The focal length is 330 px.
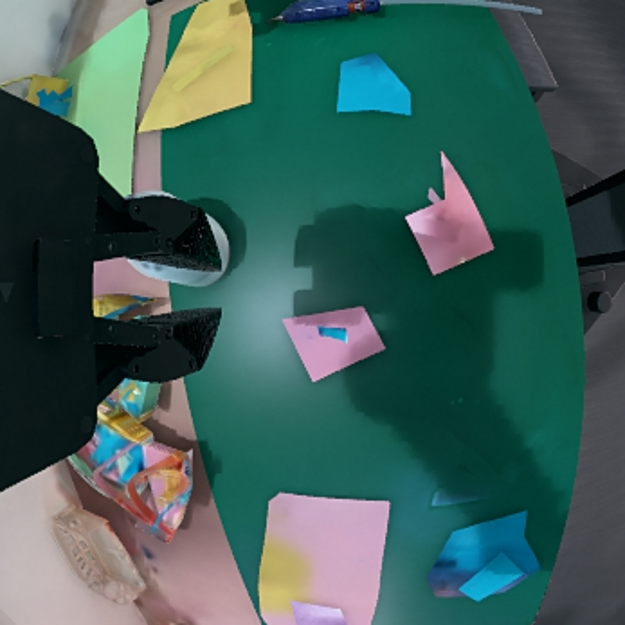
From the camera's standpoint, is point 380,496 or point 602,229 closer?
point 380,496

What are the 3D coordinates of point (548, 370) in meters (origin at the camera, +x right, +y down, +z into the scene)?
(0.218, 0.054, 0.251)

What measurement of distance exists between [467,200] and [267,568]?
0.448m

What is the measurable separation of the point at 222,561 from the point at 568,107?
1.603 metres

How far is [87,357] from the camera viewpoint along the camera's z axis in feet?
0.227

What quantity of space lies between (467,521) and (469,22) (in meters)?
0.538

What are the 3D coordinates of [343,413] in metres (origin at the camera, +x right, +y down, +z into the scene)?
(0.027, 0.091, 0.289)

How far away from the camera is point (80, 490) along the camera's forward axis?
0.375 metres

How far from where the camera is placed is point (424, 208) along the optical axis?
265mm

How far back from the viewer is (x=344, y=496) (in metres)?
0.294

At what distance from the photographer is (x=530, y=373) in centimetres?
25.5

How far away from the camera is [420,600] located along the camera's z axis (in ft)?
0.939

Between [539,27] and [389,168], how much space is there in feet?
4.863

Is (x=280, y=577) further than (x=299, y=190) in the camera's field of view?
Yes

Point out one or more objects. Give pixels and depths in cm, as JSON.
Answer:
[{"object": "blue paper scrap", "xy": [373, 87], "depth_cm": 26.2}, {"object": "yellow sheet", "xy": [231, 17], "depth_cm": 28.3}, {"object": "blue paper sheet", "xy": [501, 537], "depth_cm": 26.2}]

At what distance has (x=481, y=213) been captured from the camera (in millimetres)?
256

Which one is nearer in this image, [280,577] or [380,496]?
[380,496]

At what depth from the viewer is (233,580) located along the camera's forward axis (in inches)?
13.06
